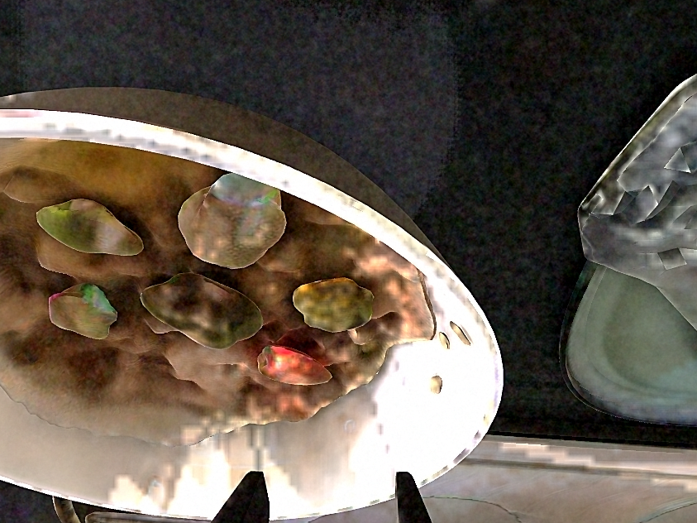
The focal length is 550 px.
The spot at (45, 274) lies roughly 10cm from the fingertips.
